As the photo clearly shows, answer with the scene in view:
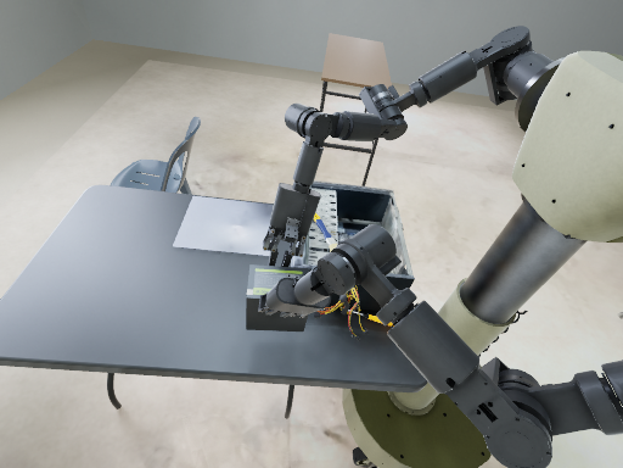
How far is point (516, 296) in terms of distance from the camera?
79.0cm

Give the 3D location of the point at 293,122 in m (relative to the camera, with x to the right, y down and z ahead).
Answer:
(-0.038, -0.237, 0.735)

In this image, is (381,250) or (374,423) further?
(374,423)

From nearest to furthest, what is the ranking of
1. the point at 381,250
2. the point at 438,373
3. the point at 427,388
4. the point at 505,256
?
the point at 438,373 < the point at 381,250 < the point at 505,256 < the point at 427,388

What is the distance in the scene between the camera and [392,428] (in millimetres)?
1229

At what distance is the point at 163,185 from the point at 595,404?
1697mm

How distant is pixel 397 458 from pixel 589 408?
37.44 inches

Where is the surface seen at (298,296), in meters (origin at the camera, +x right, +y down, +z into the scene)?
(-0.020, 0.100, 0.550)

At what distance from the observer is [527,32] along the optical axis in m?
0.795

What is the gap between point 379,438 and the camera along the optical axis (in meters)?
1.201

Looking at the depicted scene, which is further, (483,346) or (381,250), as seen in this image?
(483,346)

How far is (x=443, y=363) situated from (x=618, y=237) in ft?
1.419

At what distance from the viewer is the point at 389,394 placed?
51.25 inches

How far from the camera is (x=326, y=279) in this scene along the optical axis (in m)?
0.475

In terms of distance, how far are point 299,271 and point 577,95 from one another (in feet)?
2.012

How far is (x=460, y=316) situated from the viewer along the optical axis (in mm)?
906

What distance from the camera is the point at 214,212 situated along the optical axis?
132.1cm
